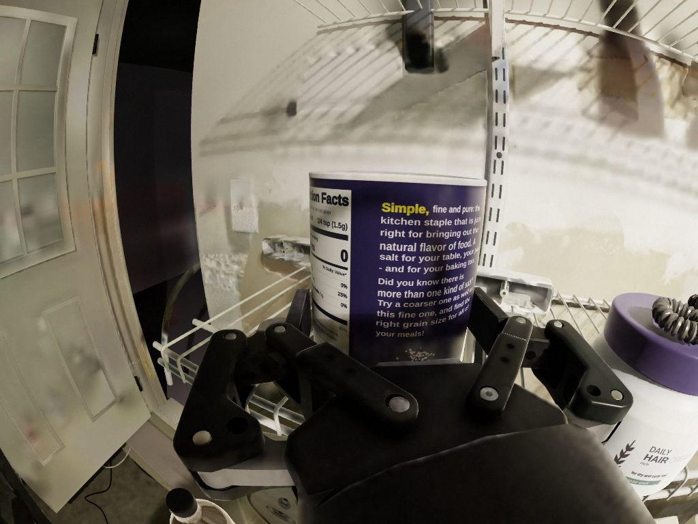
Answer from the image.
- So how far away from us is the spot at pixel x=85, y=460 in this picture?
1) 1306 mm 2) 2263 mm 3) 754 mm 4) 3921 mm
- 3)
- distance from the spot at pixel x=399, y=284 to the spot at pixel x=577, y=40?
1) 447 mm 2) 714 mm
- 1)
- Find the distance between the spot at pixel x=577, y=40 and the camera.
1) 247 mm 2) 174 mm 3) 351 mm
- 1)
